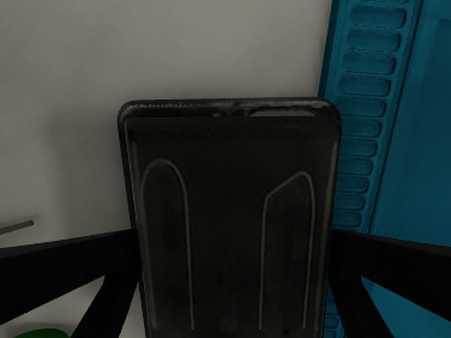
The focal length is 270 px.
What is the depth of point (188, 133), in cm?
7.8
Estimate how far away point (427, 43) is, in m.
0.080
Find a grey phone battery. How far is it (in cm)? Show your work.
Position in the image: (205, 254)
Edge pixels: (139, 244), (330, 242)
Apparent span = sqrt((330 - 139)^2 + (244 - 242)^2) = 191 px
True span: about 6.2 cm
Depth = focal length * true span / apparent span = 270 * 6.2 / 191 = 8.8 cm
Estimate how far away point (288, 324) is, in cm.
9.6
